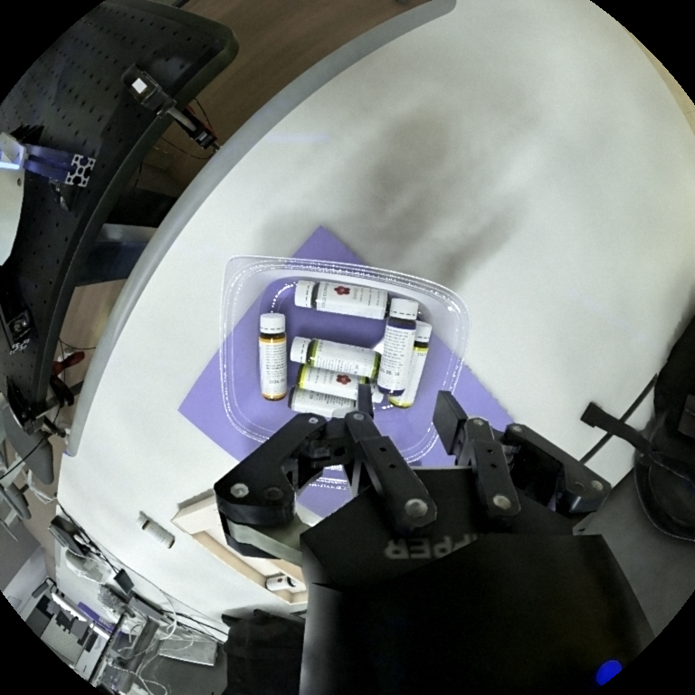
| sensor-to-yellow banded bottle @ (347, 382) distance | 9.9 inches |
| sensor-to-navy banded bottle @ (400, 348) distance | 8.8 inches |
| sensor-to-pixel (559, 332) distance | 10.1 inches |
| sensor-to-pixel (518, 277) distance | 9.6 inches |
| sensor-to-pixel (634, 346) distance | 10.1 inches |
| sensor-to-pixel (516, 131) distance | 7.9 inches |
